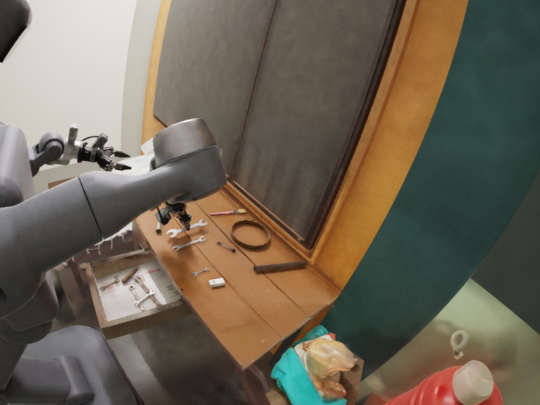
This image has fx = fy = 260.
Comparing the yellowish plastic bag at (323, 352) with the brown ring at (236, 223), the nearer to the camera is the yellowish plastic bag.
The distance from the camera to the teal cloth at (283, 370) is 25.2 inches.
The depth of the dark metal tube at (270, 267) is 35.6 inches.
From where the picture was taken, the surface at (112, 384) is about 29.2 inches away.
